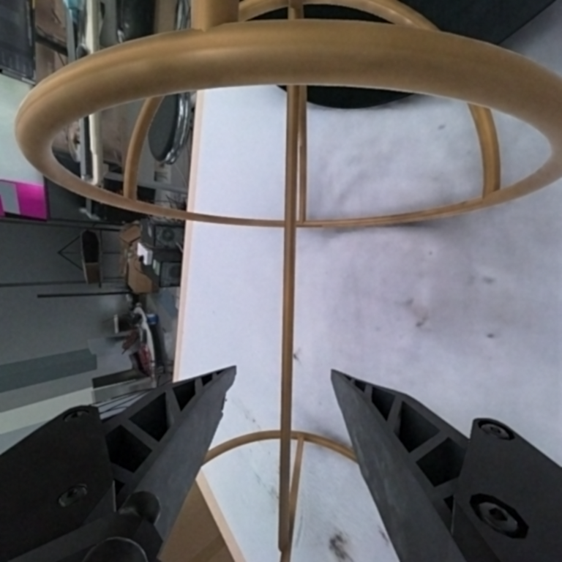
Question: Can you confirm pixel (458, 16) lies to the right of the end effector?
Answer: Yes.

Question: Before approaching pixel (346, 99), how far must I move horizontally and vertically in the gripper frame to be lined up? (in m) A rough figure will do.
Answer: Right: 0.04 metres and up: 0.17 metres.

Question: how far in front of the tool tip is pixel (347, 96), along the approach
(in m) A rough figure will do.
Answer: 0.07 metres.

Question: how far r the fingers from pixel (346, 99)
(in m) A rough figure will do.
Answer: 0.19 metres.

